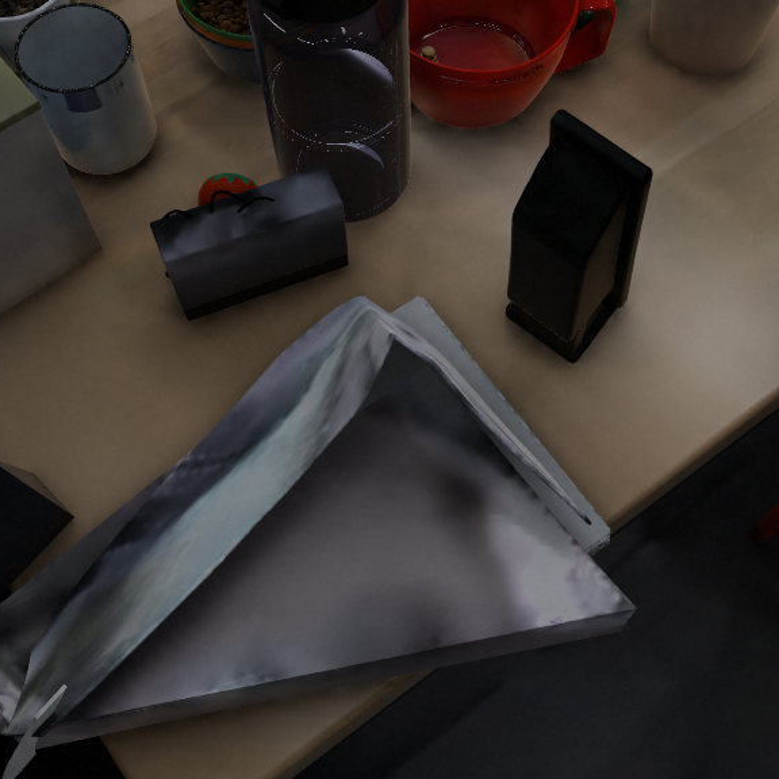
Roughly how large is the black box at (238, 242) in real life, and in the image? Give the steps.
Real size ≈ 11.3 cm
Edge pixels: (166, 268), (343, 207)
Size in pixels = sqrt((343 - 166)^2 + (268 - 207)^2) = 187 px
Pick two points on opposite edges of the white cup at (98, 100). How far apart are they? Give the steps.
Real size ≈ 11.1 cm
Edge pixels: (52, 8), (131, 166)
Size in pixels = sqrt((131 - 52)^2 + (166 - 8)^2) = 177 px
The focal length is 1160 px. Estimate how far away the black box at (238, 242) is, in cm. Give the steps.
Depth = focal length * real size / size in pixels = 1160 * 11.3 / 187 = 70.1 cm
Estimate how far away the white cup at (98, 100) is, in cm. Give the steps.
Depth = focal length * real size / size in pixels = 1160 * 11.1 / 177 = 72.7 cm
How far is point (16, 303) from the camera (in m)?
0.759
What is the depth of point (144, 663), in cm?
62.2
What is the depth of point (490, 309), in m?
0.761
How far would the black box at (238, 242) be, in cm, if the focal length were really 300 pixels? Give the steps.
Depth = focal length * real size / size in pixels = 300 * 11.3 / 187 = 18.1 cm
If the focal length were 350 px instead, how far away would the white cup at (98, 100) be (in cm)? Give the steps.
Depth = focal length * real size / size in pixels = 350 * 11.1 / 177 = 21.9 cm
